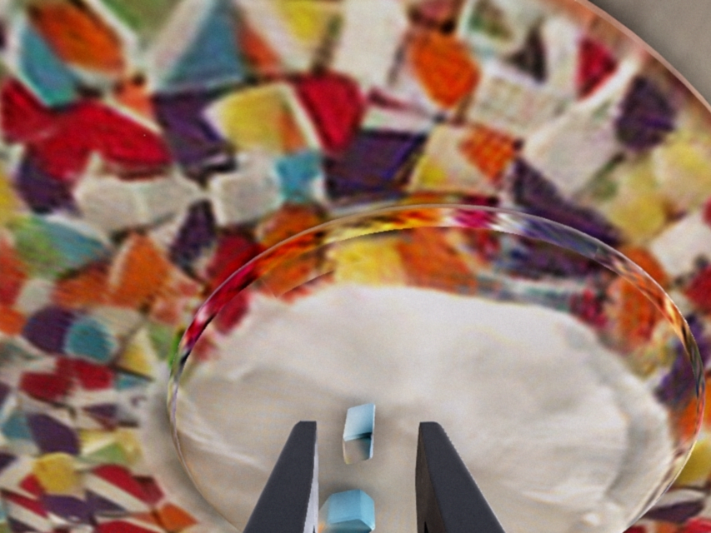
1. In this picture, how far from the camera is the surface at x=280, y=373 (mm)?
149 mm
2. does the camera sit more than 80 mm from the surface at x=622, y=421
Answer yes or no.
yes
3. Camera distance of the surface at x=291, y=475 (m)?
0.118 m
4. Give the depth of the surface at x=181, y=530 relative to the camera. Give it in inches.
7.3 in
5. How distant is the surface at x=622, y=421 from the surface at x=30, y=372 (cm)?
10.7 cm
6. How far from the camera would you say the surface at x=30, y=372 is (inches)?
6.2 in
